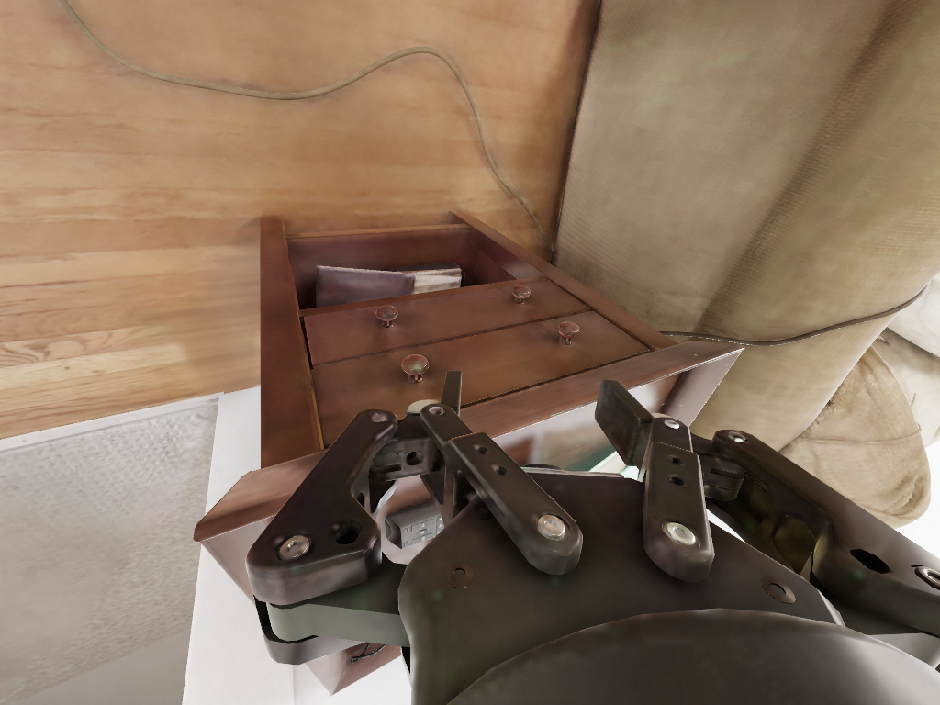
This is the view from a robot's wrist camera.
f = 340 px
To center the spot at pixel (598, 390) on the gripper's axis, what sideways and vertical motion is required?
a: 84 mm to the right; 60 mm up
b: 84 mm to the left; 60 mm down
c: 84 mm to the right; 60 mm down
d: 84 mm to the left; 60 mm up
c
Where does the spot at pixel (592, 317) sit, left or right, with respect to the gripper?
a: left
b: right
b
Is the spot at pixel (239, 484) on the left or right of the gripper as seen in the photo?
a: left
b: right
a
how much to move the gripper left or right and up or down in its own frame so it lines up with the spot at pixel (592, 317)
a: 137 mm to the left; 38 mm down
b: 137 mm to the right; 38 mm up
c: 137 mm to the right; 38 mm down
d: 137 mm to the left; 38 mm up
c
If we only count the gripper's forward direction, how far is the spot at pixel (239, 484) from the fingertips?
20 mm.
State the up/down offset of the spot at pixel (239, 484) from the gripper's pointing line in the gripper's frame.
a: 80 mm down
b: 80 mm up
a
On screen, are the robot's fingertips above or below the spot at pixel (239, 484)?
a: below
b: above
b
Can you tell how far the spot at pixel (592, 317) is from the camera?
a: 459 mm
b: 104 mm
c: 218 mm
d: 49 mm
a
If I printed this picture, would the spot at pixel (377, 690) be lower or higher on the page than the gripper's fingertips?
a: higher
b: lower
b
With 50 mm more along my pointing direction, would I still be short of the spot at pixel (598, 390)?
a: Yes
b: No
a
